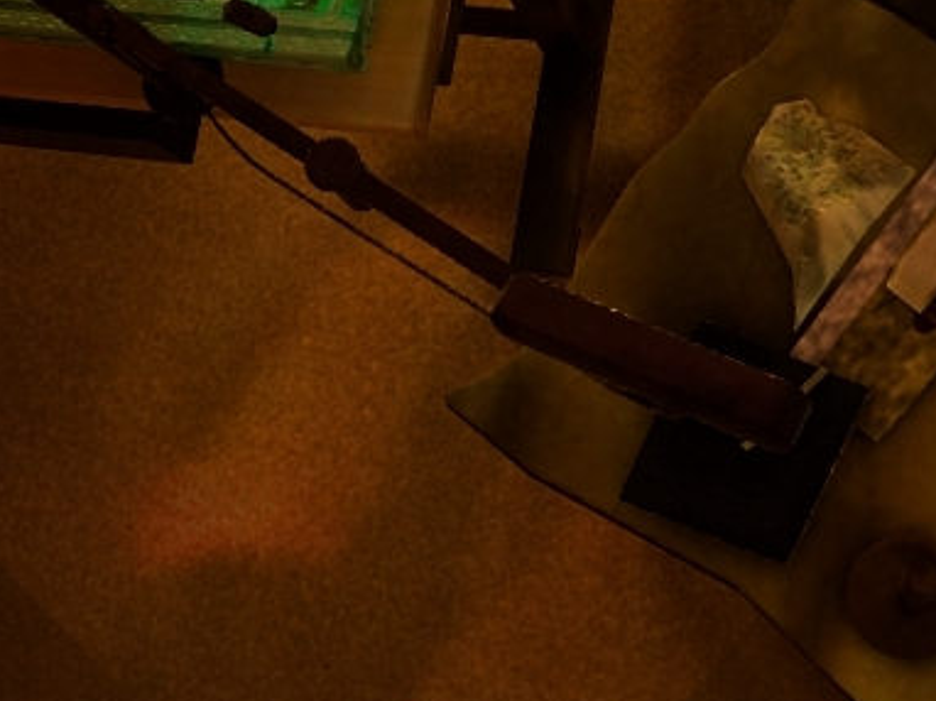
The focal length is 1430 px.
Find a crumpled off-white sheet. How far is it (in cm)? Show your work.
Pixel: (822, 162)
Edges: (744, 166), (852, 248)
Span in pixels = √((852 − 744)² + (248 − 166)²) = 136 px
Actual span ≈ 11.8 cm
Distance = focal length × actual span / span in pixels = 1430 × 11.8 / 136 = 124.1 cm
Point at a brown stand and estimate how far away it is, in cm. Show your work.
Pixel: (927, 599)
Edges: (909, 534), (909, 658)
Span in pixels = 658 − 534 = 124 px
Actual span ≈ 9.7 cm
Distance = focal length × actual span / span in pixels = 1430 × 9.7 / 124 = 111.9 cm
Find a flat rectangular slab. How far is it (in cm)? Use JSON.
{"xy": [866, 351], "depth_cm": 118.8}
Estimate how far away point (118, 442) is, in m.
1.927
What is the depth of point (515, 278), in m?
0.743
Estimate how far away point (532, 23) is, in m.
1.675
